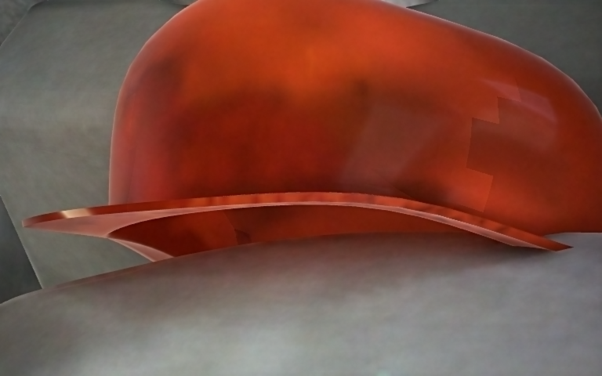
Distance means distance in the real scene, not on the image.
The straight-line distance between pixel column 357, row 84 and pixel column 91, row 87 is 263 mm.
Measured from the camera, the closer of pixel column 81, row 250 and pixel column 389, row 308 is pixel column 389, row 308.
The picture puts pixel column 70, row 48 at a depth of 580 mm.
The camera depth at pixel column 236, row 143 is 321 mm.
The direct distance between pixel column 70, row 48 and pixel column 389, row 308 works out to 329 mm.
The distance from the camera to pixel column 91, row 87 comes out to 548 mm.
The distance from the camera to pixel column 571, row 83 comes out to 339 mm.
